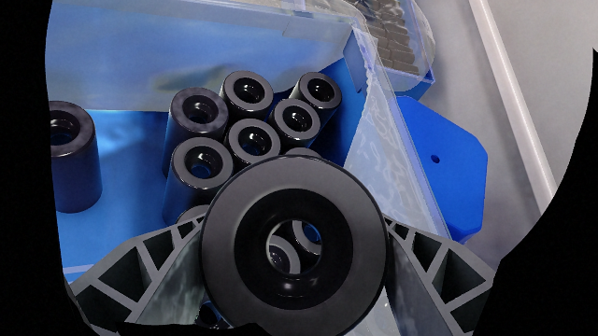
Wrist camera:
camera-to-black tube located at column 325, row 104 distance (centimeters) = 40
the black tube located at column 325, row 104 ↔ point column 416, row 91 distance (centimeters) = 119
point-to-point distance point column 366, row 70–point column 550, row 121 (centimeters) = 93
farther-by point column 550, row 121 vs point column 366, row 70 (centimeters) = 68
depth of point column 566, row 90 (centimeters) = 103
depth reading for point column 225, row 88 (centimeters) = 37
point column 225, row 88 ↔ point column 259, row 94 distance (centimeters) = 4
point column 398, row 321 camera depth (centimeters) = 10
